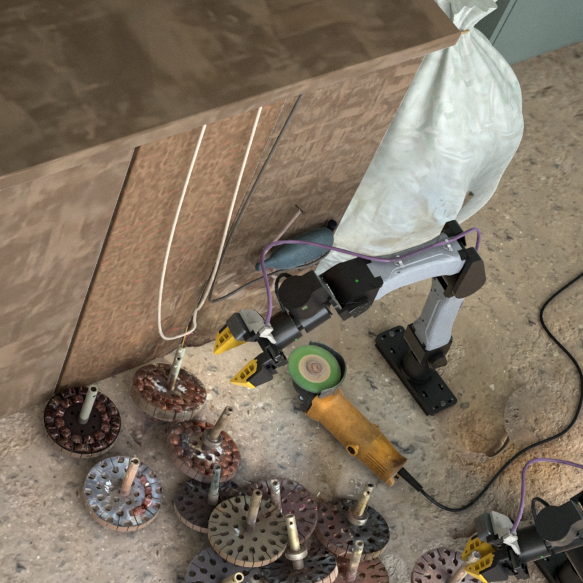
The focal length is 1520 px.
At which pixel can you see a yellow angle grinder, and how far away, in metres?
(354, 430), 2.813 metres

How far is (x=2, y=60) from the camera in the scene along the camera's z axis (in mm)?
2099

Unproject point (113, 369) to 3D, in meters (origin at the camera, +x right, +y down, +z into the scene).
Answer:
(-0.327, 0.144, 2.787)

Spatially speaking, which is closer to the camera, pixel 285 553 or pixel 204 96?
pixel 204 96

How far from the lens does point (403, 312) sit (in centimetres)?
309.0

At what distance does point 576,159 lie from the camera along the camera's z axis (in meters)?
3.500

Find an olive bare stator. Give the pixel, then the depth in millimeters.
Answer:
(267,539), 2605 millimeters

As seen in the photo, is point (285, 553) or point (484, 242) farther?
point (484, 242)

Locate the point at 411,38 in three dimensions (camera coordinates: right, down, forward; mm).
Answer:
(187, -394, 2361)

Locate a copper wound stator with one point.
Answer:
(187, 395)

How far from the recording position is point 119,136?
2076 millimetres

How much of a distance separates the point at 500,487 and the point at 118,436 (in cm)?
74.1

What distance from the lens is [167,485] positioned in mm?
2705

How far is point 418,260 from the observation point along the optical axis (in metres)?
2.547

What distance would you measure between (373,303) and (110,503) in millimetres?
751

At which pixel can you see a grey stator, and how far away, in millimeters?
[144,484], 2652 millimeters

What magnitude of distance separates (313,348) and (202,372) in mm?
214

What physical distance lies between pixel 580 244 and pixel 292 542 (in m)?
1.118

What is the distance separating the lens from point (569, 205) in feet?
11.170

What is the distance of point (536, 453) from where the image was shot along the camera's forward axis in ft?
9.757
